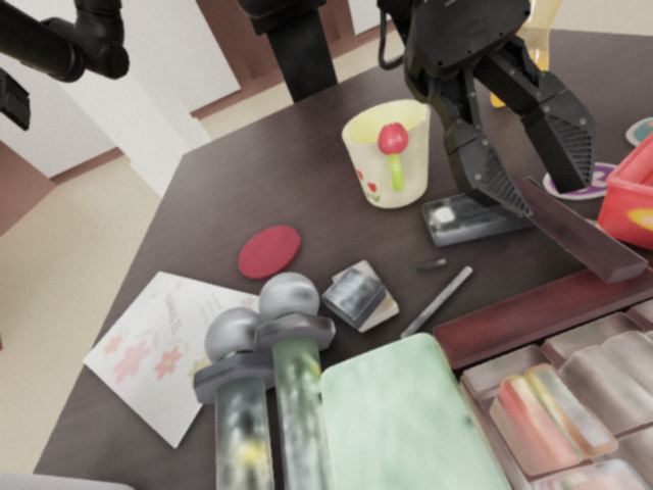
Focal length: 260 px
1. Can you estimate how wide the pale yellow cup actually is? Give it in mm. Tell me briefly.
Best guess: 87 millimetres.
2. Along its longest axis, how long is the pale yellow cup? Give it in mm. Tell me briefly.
close to 126 millimetres
